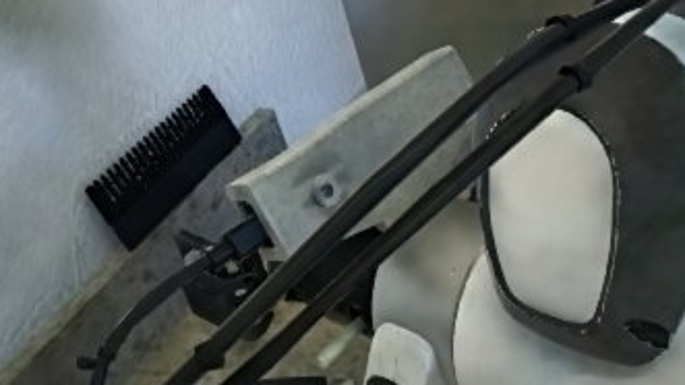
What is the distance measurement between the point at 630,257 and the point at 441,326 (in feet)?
0.338

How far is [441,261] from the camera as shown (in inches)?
12.51

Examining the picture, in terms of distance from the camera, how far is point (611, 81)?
22.2cm

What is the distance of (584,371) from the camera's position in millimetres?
266

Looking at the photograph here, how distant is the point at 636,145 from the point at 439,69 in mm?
144

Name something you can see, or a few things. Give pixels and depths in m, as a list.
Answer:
- comb (191, 152): 0.597 m

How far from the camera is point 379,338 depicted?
0.336 meters

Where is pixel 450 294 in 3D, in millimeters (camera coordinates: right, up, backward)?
(43, -41, -309)

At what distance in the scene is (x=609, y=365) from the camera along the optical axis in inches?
10.21

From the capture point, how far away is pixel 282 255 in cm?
29.7

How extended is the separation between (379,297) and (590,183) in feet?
0.435

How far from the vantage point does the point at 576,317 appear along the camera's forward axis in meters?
0.246

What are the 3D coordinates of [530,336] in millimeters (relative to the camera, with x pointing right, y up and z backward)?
(68, -52, -283)

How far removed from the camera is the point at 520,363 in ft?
0.948
